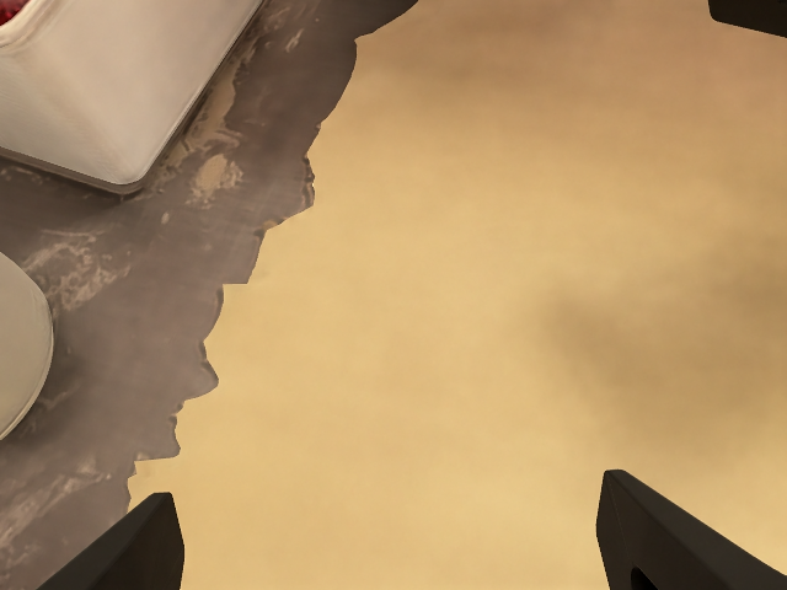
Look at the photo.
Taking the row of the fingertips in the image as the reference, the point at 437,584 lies below it.
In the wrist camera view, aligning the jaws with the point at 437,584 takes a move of 0.6in to the right and 3.3in down.
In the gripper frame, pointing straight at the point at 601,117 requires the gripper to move up.
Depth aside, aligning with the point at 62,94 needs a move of 4.1in to the left and 1.5in up.
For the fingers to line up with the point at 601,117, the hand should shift 3.5in to the right.
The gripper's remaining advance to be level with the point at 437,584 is 2.1in.
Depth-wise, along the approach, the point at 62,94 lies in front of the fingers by 6.1in.
